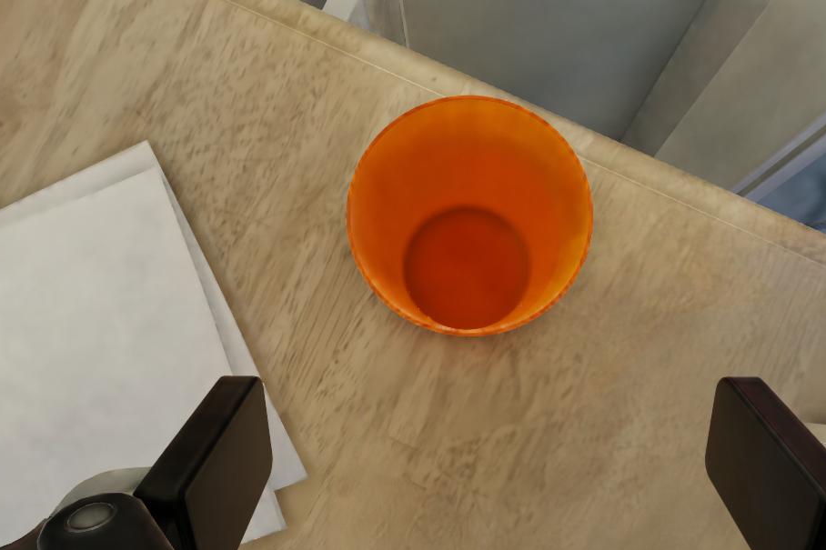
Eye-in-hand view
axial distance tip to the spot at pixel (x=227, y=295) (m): 0.14
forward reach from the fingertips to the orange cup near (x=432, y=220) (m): 0.16
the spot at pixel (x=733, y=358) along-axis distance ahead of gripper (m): 0.13
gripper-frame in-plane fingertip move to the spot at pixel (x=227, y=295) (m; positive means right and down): (-0.11, 0.03)
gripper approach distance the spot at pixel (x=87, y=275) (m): 0.15
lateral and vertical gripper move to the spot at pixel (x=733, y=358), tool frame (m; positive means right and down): (0.12, 0.06)
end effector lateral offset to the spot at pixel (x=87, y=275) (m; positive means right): -0.17
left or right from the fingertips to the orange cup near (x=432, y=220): left
